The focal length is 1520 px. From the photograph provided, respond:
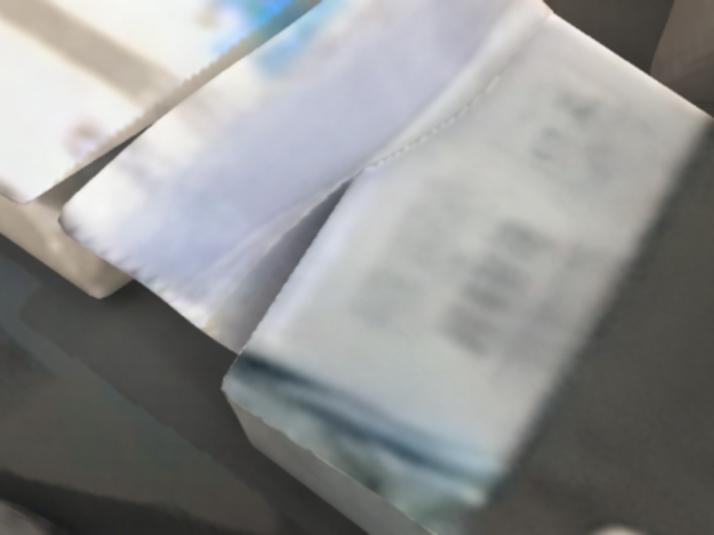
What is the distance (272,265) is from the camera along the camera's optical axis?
33.6 centimetres

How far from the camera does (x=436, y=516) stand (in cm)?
30.2

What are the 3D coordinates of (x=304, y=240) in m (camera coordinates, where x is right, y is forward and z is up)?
(-0.012, 0.336, 0.006)

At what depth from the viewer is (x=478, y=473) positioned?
0.30 meters

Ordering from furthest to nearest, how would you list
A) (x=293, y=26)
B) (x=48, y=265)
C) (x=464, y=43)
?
(x=48, y=265) > (x=464, y=43) > (x=293, y=26)

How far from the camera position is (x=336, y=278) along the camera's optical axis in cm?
32.2

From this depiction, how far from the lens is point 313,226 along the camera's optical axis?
335 millimetres

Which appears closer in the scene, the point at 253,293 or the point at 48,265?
the point at 253,293

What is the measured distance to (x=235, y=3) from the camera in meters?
0.31

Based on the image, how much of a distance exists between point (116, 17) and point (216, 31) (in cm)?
2.2

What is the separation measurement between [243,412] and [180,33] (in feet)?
0.27

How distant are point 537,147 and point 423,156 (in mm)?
25

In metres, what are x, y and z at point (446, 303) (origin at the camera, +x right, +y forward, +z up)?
(0.019, 0.317, -0.008)

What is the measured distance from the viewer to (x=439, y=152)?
32.8cm

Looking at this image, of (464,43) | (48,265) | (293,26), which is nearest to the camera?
(293,26)

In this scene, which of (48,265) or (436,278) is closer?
(436,278)

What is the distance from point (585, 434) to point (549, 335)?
0.072ft

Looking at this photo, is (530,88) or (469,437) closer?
(469,437)

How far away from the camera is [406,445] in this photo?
307 millimetres

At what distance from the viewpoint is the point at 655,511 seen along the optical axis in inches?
11.75

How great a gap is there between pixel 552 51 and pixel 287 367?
0.296 ft

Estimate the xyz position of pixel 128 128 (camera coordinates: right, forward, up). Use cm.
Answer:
(-4.8, 31.7, 2.9)
